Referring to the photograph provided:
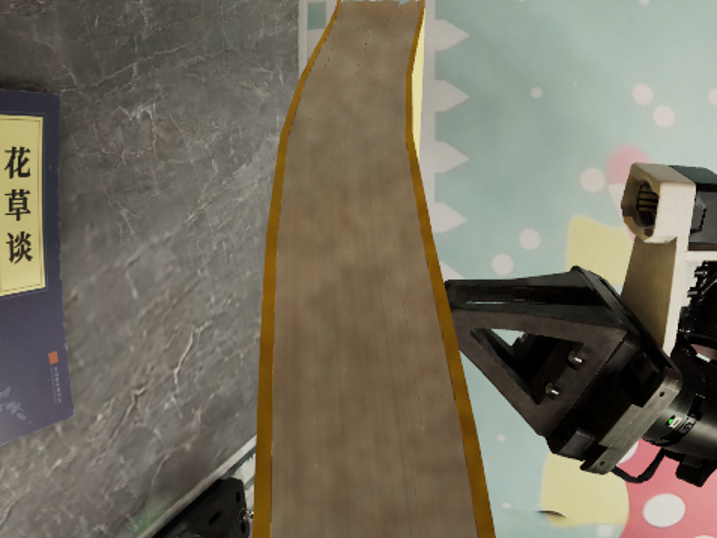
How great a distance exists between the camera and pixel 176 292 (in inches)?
16.61

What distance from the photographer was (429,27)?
1.779ft

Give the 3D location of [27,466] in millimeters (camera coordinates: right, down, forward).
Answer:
(-194, 114, 296)

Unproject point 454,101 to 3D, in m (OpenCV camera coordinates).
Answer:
(0.092, -0.162, 0.550)

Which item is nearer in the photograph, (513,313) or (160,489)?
(513,313)

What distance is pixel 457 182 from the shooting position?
1.866ft

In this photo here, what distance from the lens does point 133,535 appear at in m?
0.38

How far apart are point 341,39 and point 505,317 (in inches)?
6.84

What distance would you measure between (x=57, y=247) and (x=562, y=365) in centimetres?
26.9

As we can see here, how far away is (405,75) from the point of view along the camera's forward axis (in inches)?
3.49

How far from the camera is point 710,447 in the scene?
0.29 m

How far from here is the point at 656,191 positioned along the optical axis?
0.23 meters

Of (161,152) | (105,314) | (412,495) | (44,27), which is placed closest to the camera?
(412,495)

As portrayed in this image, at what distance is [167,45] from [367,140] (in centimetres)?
36.7

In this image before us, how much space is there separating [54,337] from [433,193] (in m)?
0.39

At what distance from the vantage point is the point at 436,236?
59.2 centimetres

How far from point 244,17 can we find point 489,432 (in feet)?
1.59

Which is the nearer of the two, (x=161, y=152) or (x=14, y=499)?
(x=14, y=499)

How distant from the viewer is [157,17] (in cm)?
36.6

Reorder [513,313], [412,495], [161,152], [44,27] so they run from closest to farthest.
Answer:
[412,495] → [513,313] → [44,27] → [161,152]

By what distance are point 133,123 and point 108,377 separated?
16.7 centimetres

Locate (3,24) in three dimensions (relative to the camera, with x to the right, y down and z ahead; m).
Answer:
(-0.188, -0.129, 0.256)

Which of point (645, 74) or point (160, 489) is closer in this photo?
point (160, 489)
